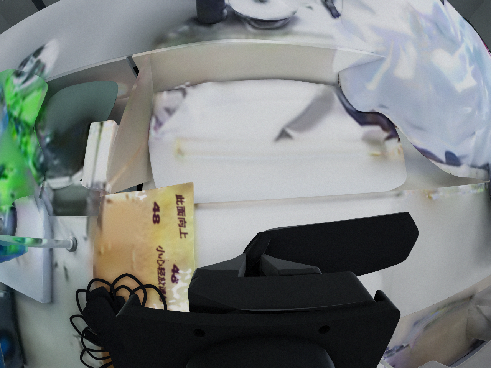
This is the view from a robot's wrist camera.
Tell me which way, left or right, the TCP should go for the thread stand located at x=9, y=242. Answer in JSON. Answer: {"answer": "left"}
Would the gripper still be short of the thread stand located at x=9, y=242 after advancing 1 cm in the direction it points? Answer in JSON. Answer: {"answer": true}
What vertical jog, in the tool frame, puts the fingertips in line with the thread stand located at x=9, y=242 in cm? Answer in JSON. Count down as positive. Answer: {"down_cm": 2.4}
